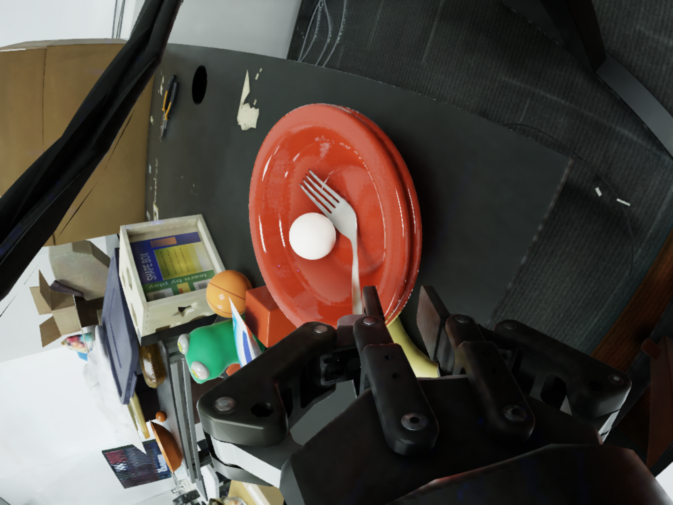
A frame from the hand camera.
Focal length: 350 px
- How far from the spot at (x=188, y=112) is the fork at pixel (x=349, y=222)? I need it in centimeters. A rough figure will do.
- around 43 cm
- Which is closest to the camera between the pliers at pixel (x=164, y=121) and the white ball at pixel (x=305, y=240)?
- the white ball
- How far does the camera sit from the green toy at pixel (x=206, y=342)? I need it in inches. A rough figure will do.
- around 15 in
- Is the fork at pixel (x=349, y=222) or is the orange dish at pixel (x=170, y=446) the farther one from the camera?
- the orange dish
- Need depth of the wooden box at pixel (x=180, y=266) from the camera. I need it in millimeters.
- around 484 mm
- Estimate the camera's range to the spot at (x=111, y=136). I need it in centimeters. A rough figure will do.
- around 5 cm
